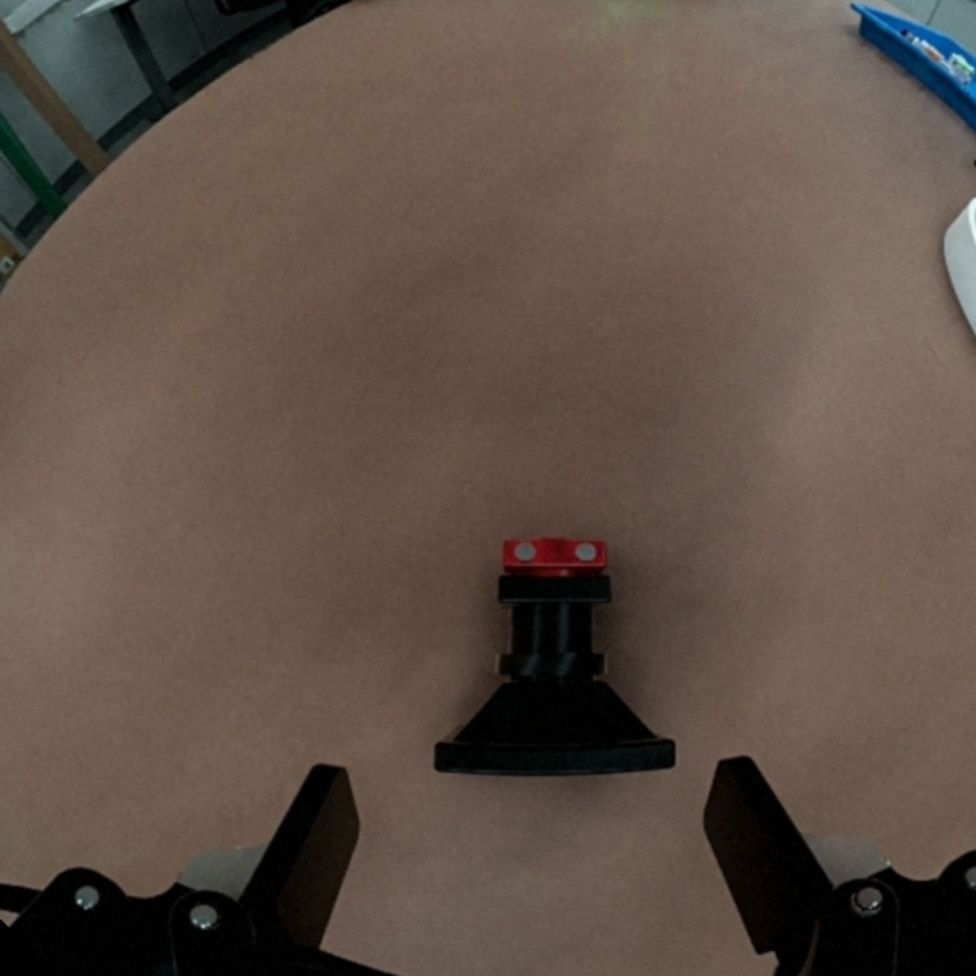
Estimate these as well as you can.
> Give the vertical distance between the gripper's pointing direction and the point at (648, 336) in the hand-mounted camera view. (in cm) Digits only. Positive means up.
10.3
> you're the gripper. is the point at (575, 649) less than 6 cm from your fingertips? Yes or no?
Yes
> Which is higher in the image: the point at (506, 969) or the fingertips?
The fingertips
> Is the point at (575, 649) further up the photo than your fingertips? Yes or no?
Yes
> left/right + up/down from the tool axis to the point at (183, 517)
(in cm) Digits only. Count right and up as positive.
[-12.1, 4.1]
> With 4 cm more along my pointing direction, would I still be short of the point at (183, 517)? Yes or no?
Yes
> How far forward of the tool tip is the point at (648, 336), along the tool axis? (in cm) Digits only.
8.7
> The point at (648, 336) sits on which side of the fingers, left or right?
right
